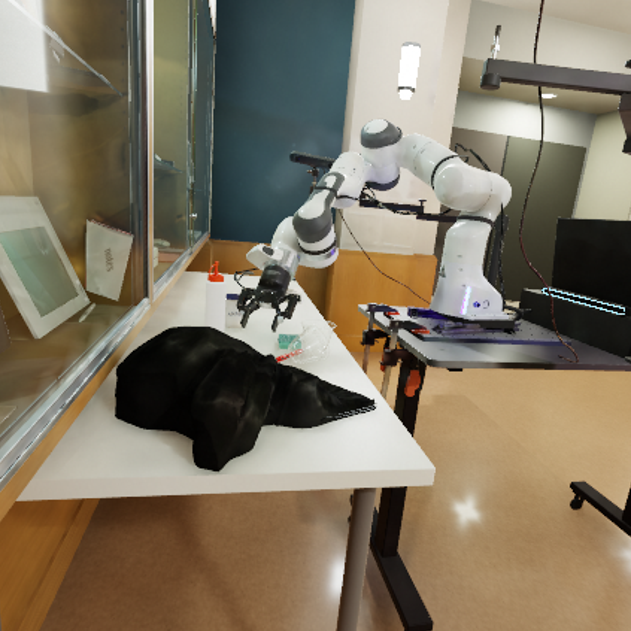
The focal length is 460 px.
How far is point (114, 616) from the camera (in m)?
1.285
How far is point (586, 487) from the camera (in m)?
1.985
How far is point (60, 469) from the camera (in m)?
0.615
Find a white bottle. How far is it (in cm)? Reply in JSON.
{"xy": [218, 319], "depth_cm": 124.5}
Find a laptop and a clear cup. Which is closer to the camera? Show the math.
Laptop: pixel (606, 248), depth ~ 129.8 cm
Clear cup: pixel (314, 337), depth ~ 111.5 cm
Compare the depths: 111.5 < 129.8
Closer to the camera: clear cup
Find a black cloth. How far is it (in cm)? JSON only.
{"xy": [152, 385], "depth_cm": 71.9}
